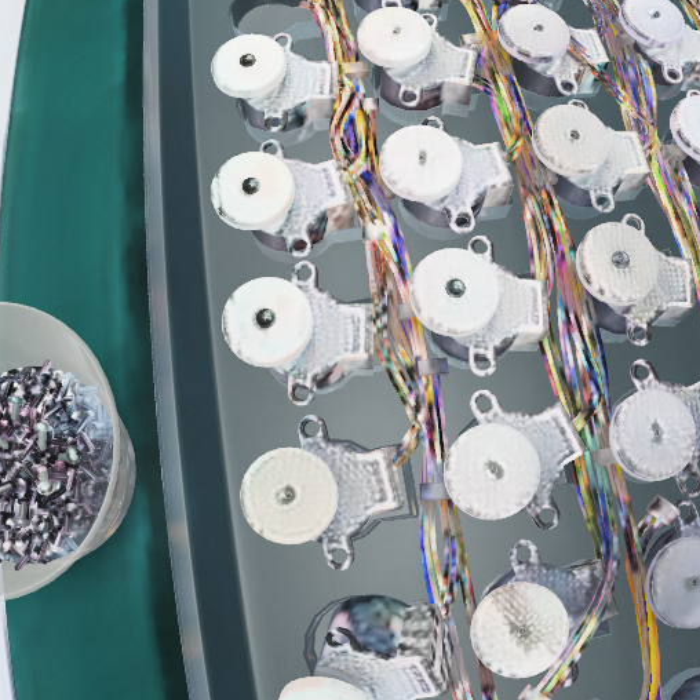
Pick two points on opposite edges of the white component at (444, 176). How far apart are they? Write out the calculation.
Real span ≈ 2.6 cm
Endpoints: (425, 223), (460, 138)
Span in the image = sqrt((460 - 425)^2 + (223 - 138)^2) = 92 px
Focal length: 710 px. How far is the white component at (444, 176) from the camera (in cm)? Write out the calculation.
Distance from the camera = focal length * real span / span in the image = 710 * 2.6 / 92 = 20.1 cm
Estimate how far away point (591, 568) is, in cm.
15.0
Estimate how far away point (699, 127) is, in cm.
18.0
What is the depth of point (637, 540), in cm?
15.3
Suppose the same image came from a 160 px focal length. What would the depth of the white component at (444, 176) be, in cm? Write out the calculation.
Distance from the camera = focal length * real span / span in the image = 160 * 2.6 / 92 = 4.5 cm
